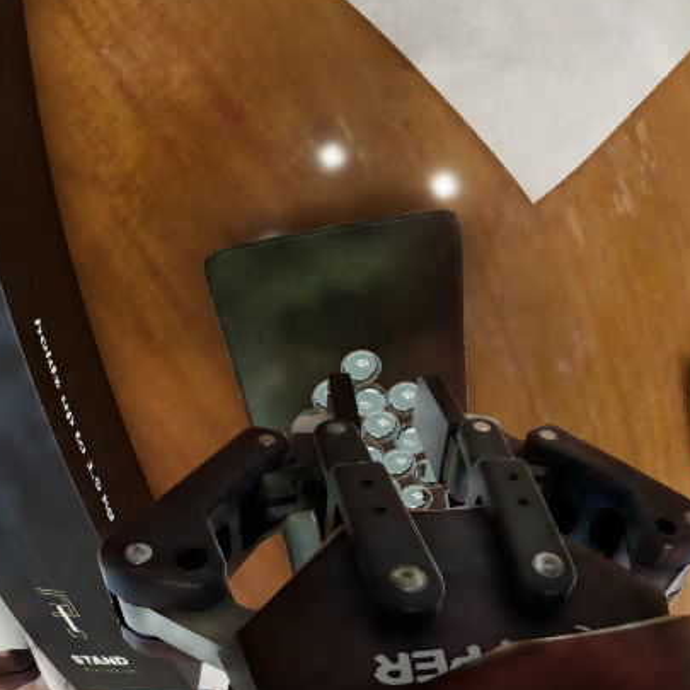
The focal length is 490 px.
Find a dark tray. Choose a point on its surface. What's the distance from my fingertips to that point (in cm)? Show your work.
Where the fingertips would meet: pixel (381, 397), depth ≈ 17.1 cm
Dark tray: pixel (290, 299), depth ≈ 19.9 cm
Forward = object depth - fingertip depth = 19.9 - 17.1 = 2.8 cm
Right of the fingertips ≈ -3.3 cm
Down from the fingertips ≈ -3.7 cm
Straight-line distance = √(forward² + right² + down²) = √(2.8² + (-3.3)² + (-3.7)²) = 5.7 cm
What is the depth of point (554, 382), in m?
0.24
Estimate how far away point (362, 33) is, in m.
0.19
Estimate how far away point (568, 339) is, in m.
0.23
